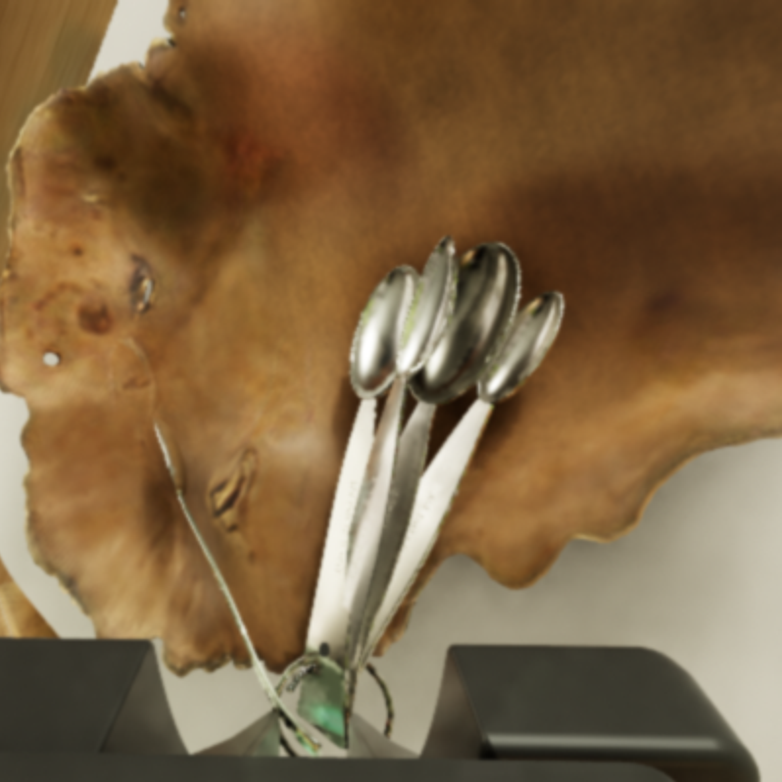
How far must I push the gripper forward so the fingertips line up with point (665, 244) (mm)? 48
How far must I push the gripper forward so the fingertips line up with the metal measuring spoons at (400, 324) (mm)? 75
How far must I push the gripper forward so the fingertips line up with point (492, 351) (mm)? 44
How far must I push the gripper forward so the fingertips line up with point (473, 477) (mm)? 34
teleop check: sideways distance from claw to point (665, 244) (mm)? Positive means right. +92
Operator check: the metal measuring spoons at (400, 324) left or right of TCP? right
